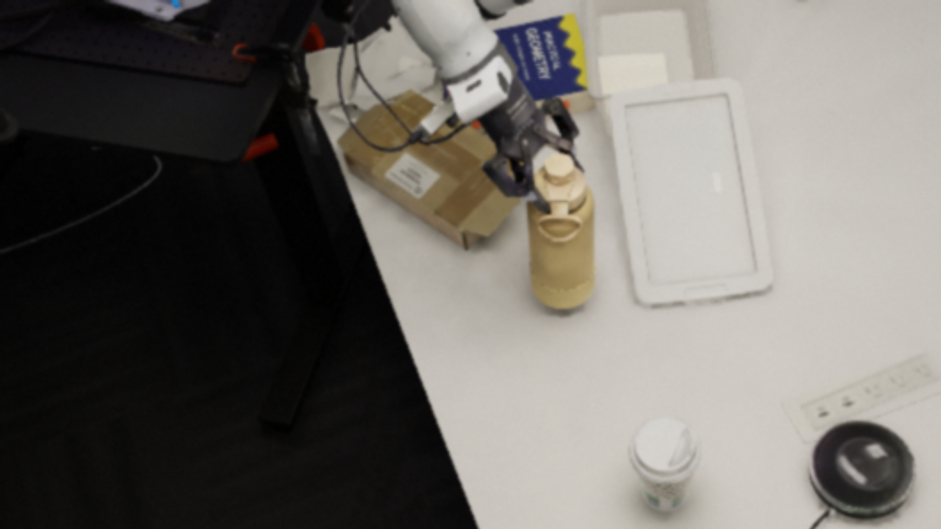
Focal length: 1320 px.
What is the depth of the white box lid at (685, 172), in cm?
204.3
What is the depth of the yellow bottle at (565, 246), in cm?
180.7
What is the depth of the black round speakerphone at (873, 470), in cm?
169.0
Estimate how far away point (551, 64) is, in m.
2.135
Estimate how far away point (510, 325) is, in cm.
190.5
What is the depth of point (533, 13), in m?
2.271
